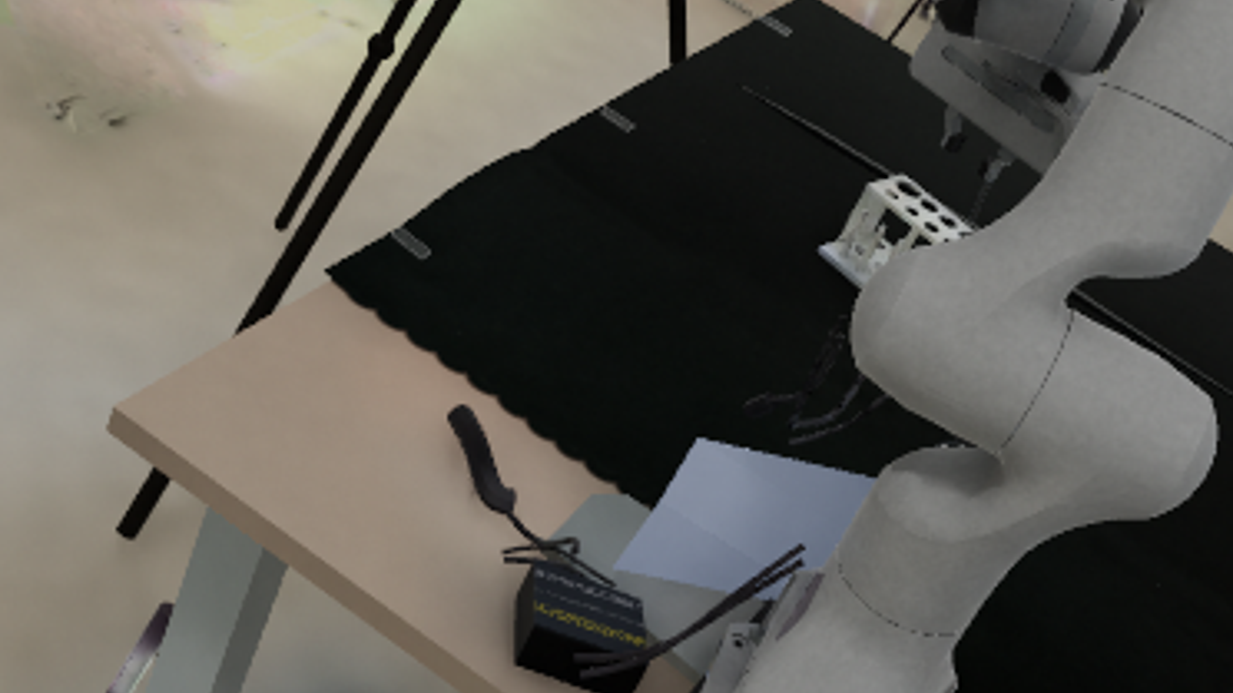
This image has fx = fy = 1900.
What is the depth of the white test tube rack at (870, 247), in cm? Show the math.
True size ≈ 12.5 cm
Opposite edges: (855, 281), (927, 194)
Apparent size = √((927 − 855)² + (281 − 194)²) = 113 px
Depth = focal length × true size / apparent size = 1900 × 12.5 / 113 = 210.2 cm
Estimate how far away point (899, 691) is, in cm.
134.9
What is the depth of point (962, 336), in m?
1.225
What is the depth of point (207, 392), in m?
1.512
